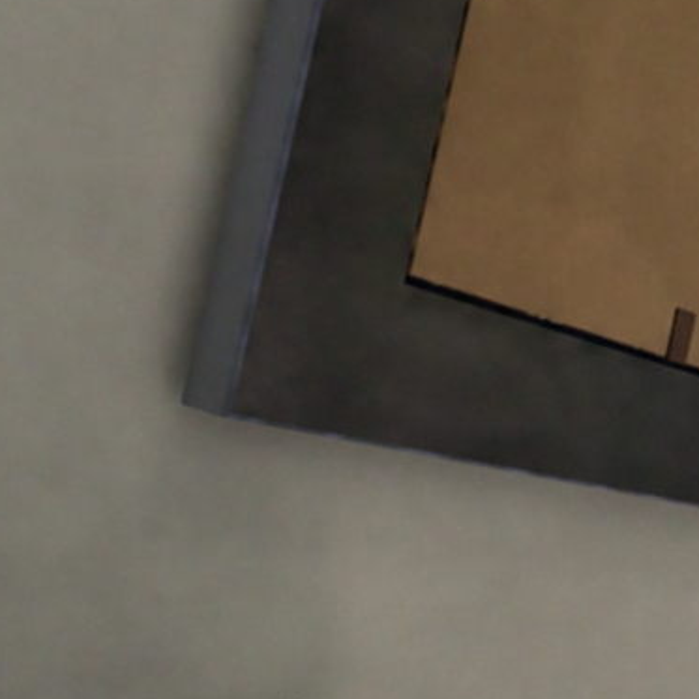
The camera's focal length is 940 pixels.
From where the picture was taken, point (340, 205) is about 10.6 cm away.
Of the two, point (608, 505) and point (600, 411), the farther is point (608, 505).
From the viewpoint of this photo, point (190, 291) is 11.1 cm away.
